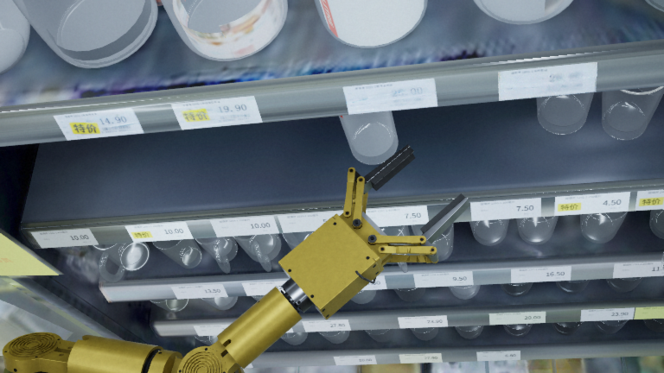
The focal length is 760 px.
Q1. Could you estimate how far the spot at <388, 259> is from the camera?
A1. roughly 92.0 cm

Q2. Could you tell me how far apart the spot at <277, 335> and the spot at <322, 242> really are?
A2. roughly 12.2 cm

Q3. What distance is there between the spot at <394, 157> and the spot at <90, 357>?
A3. roughly 45.3 cm

Q4. How much distance separates the camera from the spot at <394, 157>?
A4. roughly 96.3 cm

Q5. what is distance of the spot at <58, 339> to the camera
A5. roughly 101.4 cm

Q6. How far off is the spot at <322, 242> from whoever took this picture?
A6. roughly 91.9 cm

